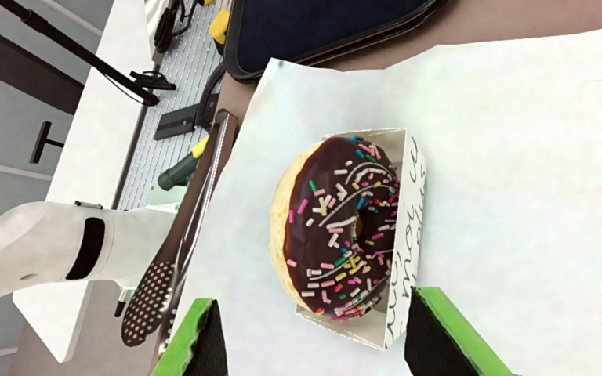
Q1. Under 7 cm from my fingertips to the chocolate donut located at (330, 274)? Answer yes or no.
A1. yes

Q2. How far off are the gripper fingertips from the point at (382, 51)? Use cm.
A2. 23.3 cm

Q3. Want to know: the point at (518, 260) or the point at (589, 212), nearer the gripper tips?
A3. the point at (518, 260)

